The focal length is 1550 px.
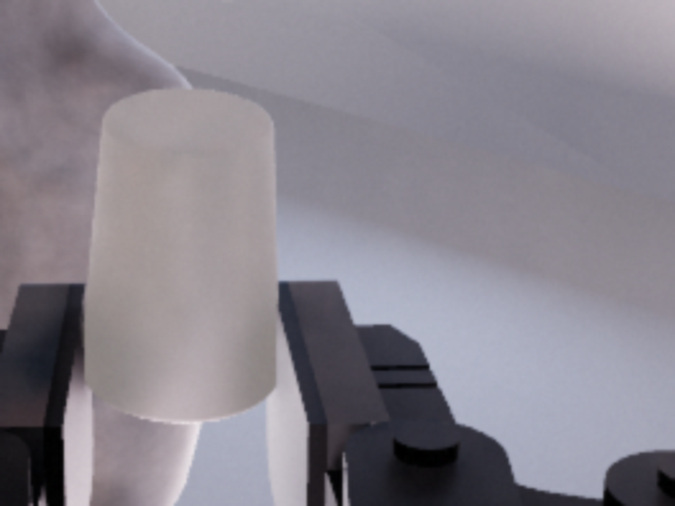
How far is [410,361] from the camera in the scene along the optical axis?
14.7cm

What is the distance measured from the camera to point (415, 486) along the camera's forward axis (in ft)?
0.37

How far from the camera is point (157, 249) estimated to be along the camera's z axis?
139 mm

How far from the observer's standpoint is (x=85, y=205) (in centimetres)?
52.2

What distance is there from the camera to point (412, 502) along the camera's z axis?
0.363 ft

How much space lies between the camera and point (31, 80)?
1.712 ft

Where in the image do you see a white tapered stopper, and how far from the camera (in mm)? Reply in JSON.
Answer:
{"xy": [177, 307], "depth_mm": 141}

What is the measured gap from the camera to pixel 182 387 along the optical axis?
0.472 ft
